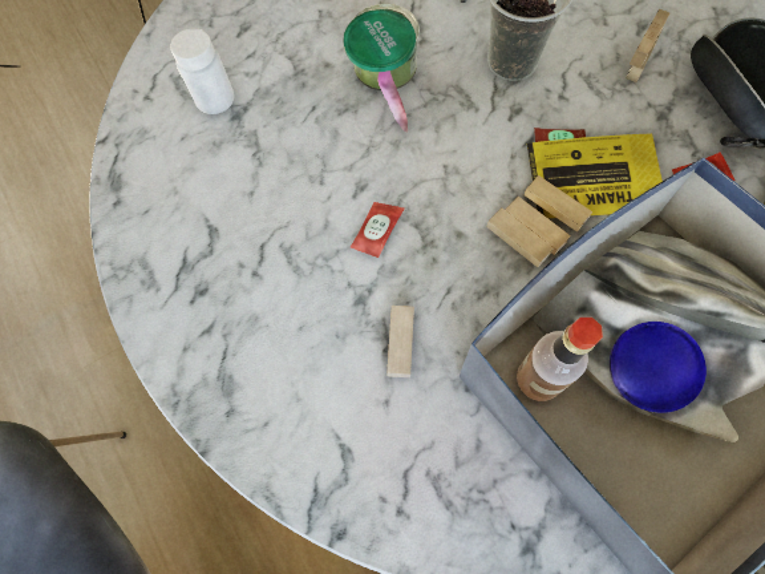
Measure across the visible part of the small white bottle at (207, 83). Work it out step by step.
Physical span ≈ 4.9 cm
Endpoints: (189, 91), (226, 76)
Span in the image = √((226 − 189)² + (91 − 76)²) = 40 px
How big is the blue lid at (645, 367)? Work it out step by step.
Physical span ≈ 8.7 cm
Endpoints: (609, 367), (706, 367)
Span in the image = 706 − 609 = 97 px
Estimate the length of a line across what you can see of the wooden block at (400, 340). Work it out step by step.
Physical span ≈ 7.8 cm
Endpoints: (398, 377), (403, 305)
Span in the image = √((403 − 398)² + (377 − 305)²) = 72 px
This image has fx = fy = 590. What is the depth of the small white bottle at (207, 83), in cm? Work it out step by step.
Distance = focal length × physical span / span in the image = 590 × 4.9 / 40 = 72.3 cm
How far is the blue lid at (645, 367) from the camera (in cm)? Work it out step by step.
Distance = focal length × physical span / span in the image = 590 × 8.7 / 97 = 52.9 cm
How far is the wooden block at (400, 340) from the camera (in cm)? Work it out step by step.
Distance = focal length × physical span / span in the image = 590 × 7.8 / 72 = 63.9 cm
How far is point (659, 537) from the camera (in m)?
0.56
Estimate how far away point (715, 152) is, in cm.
71.9
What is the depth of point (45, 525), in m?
0.87
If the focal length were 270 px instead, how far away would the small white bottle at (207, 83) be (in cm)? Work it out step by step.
Distance = focal length × physical span / span in the image = 270 × 4.9 / 40 = 33.1 cm
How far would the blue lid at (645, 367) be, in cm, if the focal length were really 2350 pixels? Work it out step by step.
Distance = focal length × physical span / span in the image = 2350 × 8.7 / 97 = 210.8 cm
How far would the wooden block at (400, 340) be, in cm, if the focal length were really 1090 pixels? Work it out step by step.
Distance = focal length × physical span / span in the image = 1090 × 7.8 / 72 = 118.1 cm
